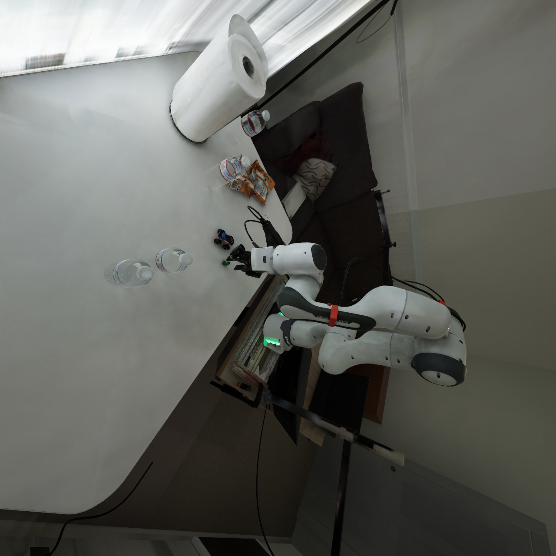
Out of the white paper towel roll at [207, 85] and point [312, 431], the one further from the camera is point [312, 431].
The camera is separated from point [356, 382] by 140 centimeters.
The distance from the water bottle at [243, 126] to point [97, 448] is 102 centimeters.
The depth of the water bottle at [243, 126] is 72 centimeters.
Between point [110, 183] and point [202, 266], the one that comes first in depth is point [110, 183].
